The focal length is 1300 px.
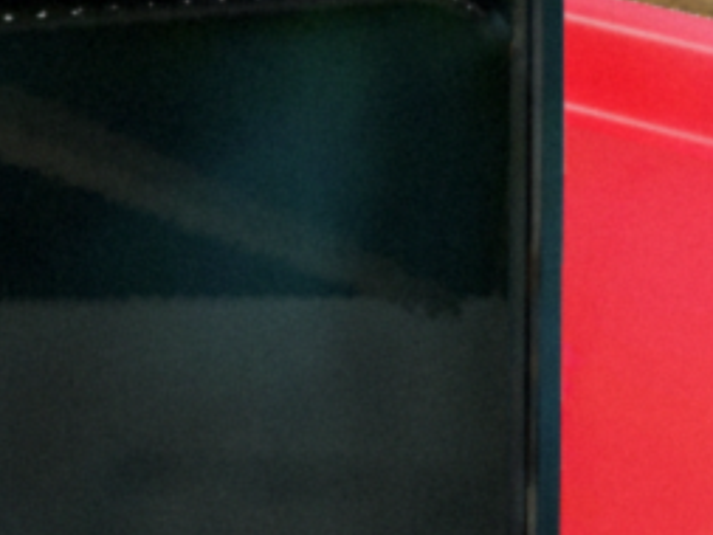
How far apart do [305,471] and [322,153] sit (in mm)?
33

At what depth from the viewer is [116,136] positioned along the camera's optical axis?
0.147 meters

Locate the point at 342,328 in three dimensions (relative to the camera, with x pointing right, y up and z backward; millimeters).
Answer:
(-1, -6, -134)

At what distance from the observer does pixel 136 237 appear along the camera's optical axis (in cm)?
14.3

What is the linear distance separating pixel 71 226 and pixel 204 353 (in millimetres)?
22

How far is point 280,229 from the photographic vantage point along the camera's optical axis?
0.454 feet

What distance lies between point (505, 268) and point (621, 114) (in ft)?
0.292

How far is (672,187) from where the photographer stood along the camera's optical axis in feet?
0.673

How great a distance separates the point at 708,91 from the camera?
198mm

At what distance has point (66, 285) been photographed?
145mm

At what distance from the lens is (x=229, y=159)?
14.2 centimetres

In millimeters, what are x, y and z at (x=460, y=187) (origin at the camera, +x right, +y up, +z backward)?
(11, 8, -133)

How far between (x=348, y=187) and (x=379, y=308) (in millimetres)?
14

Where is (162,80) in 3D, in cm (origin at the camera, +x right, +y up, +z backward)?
(-2.1, 2.1, -14.7)

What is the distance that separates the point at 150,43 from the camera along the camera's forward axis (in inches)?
5.84

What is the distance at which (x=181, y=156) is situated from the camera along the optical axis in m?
0.144
